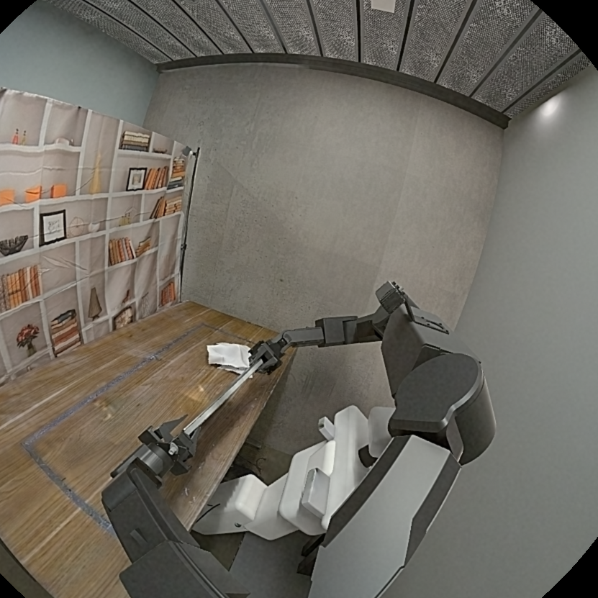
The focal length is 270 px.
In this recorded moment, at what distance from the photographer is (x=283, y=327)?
1494 millimetres

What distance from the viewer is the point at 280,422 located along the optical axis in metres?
1.633

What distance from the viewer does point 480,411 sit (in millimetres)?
240

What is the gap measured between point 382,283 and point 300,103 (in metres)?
1.079

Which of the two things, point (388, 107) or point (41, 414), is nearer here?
point (41, 414)

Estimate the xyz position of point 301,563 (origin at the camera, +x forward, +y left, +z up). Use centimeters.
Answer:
(71.0, -3.3, -106.1)

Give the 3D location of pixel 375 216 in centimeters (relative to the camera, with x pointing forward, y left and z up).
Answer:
(128.2, -38.7, 41.6)

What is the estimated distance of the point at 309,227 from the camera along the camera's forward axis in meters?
1.357

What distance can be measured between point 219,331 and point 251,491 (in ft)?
2.569

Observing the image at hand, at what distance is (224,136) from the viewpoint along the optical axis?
1.328 m

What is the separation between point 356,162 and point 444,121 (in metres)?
0.571

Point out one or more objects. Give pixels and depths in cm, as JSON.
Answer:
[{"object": "laptop", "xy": [236, 383], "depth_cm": 61.9}]

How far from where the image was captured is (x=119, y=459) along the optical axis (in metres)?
0.473

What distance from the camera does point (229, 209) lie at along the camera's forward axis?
1416mm

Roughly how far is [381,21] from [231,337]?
1.625 meters

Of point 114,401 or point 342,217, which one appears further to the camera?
point 342,217

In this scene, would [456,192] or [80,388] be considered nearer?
[80,388]

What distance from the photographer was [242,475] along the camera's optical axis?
53.76 inches
